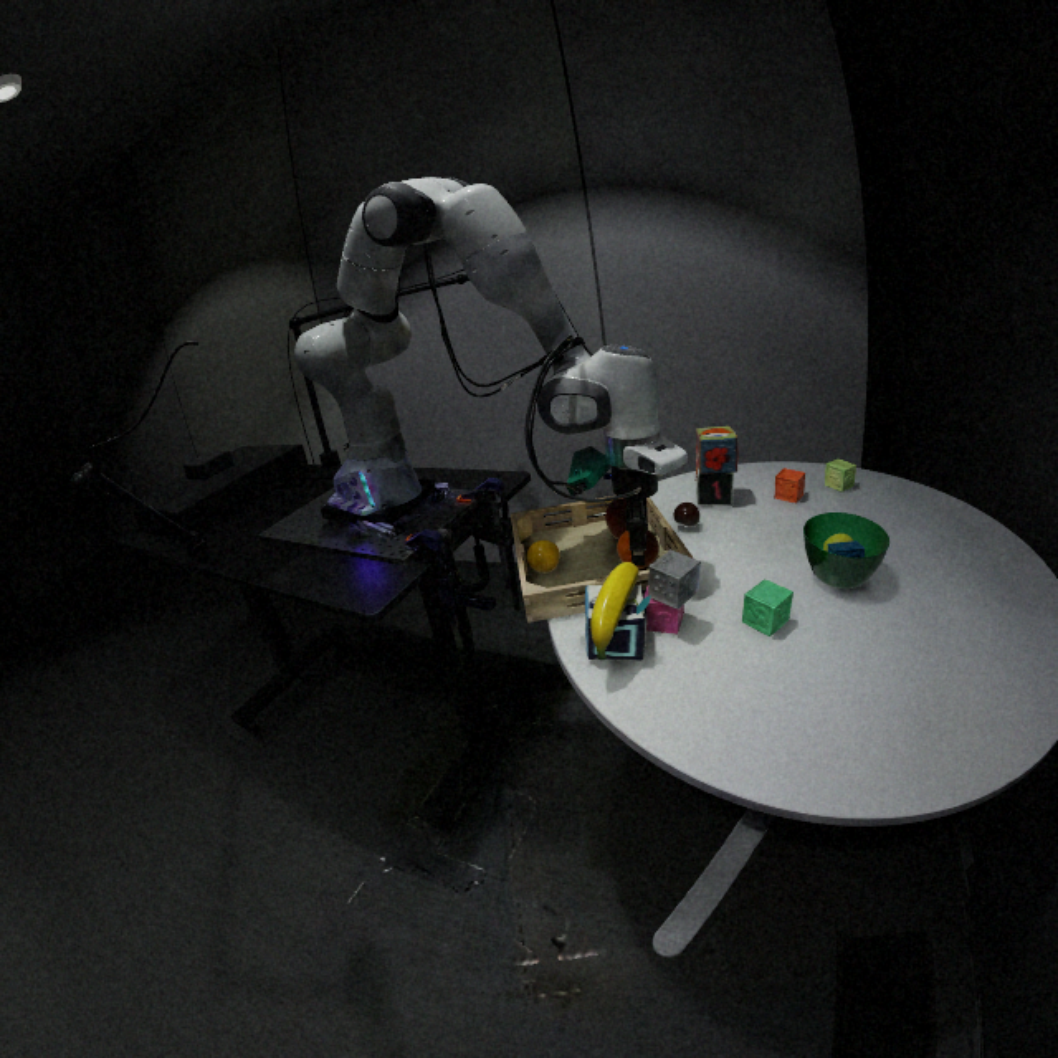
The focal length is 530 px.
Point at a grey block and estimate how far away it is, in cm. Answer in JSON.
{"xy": [676, 589], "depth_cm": 70.6}
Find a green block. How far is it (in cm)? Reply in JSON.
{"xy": [762, 614], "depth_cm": 70.8}
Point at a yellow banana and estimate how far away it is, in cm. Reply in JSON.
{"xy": [607, 600], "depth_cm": 66.9}
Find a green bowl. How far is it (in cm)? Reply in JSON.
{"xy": [873, 538], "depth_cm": 77.7}
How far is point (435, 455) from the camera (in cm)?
227.7
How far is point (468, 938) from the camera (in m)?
0.97
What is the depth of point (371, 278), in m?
0.81
